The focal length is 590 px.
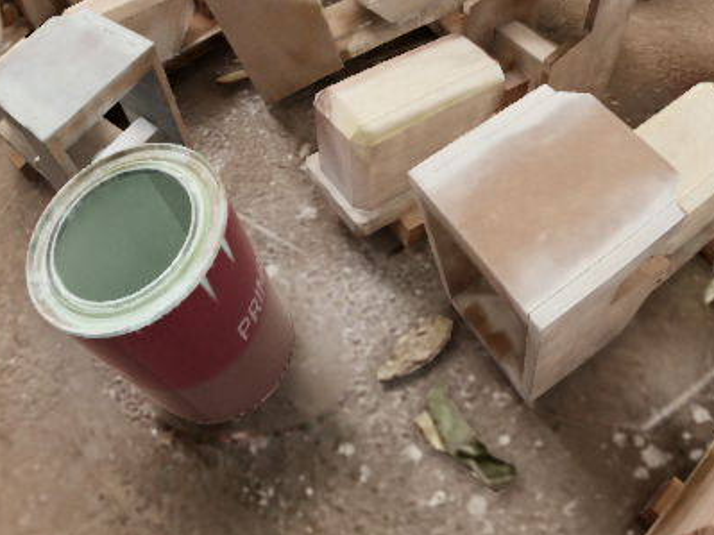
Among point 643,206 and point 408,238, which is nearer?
point 643,206

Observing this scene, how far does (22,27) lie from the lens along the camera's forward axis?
671mm

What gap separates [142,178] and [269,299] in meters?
0.107

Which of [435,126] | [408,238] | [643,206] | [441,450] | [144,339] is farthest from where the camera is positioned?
[408,238]

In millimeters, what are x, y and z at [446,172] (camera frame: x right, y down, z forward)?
(39, -42, 256)

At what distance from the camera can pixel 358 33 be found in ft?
1.731

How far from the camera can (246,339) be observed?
0.329m

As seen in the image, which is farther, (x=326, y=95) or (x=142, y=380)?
(x=326, y=95)

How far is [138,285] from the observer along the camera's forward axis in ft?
1.322

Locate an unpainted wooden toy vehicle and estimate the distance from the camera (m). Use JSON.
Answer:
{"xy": [568, 183], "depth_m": 0.239}

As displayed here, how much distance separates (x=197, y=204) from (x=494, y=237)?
0.489 feet

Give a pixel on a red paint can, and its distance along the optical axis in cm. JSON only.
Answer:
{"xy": [127, 265], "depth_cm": 38.5}

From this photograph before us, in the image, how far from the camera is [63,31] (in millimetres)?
357

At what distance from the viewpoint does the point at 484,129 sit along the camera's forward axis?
261 mm

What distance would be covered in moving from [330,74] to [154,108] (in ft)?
0.599

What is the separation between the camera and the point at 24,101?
0.328 metres

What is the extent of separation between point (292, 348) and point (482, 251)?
201 millimetres

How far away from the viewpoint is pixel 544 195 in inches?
9.42

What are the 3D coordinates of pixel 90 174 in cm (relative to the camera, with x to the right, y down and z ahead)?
(-15.5, -5.3, 31.7)
